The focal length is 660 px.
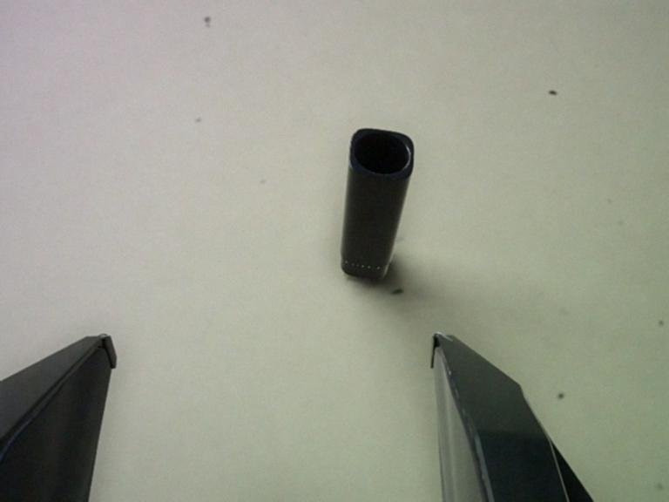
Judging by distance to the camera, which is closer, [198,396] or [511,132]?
[198,396]

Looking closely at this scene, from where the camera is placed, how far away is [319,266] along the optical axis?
136mm

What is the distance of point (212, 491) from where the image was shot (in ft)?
0.363

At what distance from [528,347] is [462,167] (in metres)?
0.045

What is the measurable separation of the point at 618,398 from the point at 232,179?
9.0 cm

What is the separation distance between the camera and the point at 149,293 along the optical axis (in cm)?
13.0

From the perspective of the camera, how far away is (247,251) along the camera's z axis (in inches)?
5.38

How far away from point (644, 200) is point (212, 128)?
0.328 ft

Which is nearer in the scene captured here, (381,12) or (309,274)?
(309,274)

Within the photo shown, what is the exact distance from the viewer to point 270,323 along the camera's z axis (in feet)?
0.420

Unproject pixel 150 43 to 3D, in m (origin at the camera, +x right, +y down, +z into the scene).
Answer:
(-0.047, -0.053, 0.169)

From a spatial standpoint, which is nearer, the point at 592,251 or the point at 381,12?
the point at 592,251

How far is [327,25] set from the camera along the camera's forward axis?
0.579 ft

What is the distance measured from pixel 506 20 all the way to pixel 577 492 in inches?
5.77

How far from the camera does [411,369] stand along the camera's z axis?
0.124 meters

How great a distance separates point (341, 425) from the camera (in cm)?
11.8

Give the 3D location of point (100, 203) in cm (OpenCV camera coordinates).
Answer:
(-5.0, -1.0, 14.1)
